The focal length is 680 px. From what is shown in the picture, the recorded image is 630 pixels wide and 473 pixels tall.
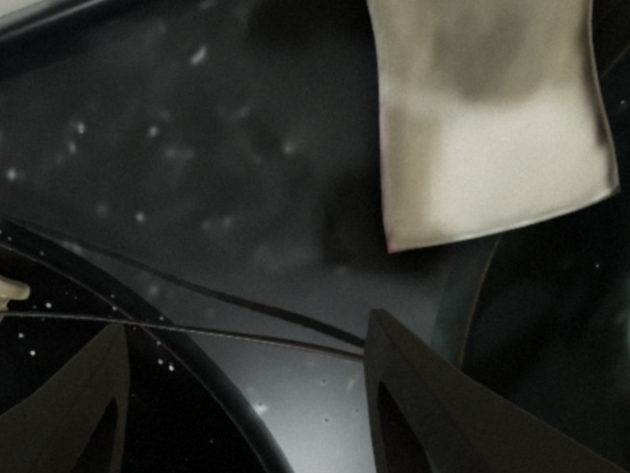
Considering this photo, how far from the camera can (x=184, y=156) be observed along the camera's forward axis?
0.943 feet

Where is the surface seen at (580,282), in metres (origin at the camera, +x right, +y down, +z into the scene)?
(0.164, 0.031, 0.445)

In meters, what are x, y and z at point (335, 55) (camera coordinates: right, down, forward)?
(0.007, -0.071, 0.278)

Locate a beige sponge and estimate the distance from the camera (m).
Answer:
(527, 118), 0.247 m

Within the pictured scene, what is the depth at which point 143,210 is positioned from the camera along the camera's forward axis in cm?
29.2

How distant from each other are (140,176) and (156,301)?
2.20 inches

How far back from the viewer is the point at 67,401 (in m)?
0.09

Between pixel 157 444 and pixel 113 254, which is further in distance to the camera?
pixel 157 444

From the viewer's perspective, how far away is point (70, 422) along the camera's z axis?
0.09m

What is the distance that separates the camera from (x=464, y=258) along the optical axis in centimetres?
28.6

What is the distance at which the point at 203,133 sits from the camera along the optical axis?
0.937 ft

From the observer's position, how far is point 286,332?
0.968ft

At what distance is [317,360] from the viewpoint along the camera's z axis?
0.971 feet

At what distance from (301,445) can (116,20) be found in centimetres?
19.8

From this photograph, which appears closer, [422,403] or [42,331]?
[422,403]

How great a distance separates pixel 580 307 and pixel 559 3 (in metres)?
0.26

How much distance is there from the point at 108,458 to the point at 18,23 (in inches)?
8.16
